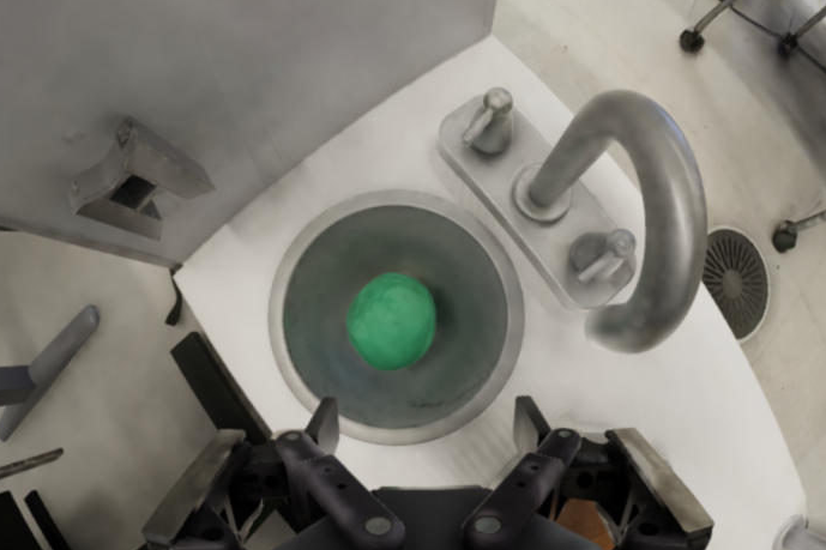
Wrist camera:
how to center the jaws on the green ball? left or right, up or down, how much
[A] left by 0.6 in, up by 1.1 in
[B] left by 0.6 in, down by 1.1 in
A
The tap knob at pixel (603, 254), left or right of the fingertips, and how much?
[A] right by 3.5 in
[B] left by 3.5 in
A
In order to align with pixel (234, 150), should the arm translate left or right?
[A] left
[B] right
A
pixel (308, 62) less than 20 in from the end effector fingertips
[A] Yes
[B] No
A
Pixel (360, 247), relative to the gripper: left side or right side?
[A] right
[B] left
B
My camera shows the tap knob at pixel (603, 254); should I move up or down in this frame to point straight at it?
[A] up
[B] down
A
fingertips to the green ball, forward component along the tool axis only?
[A] 4.4 in
[B] 3.1 in
[C] 1.5 in
[D] 2.1 in
B
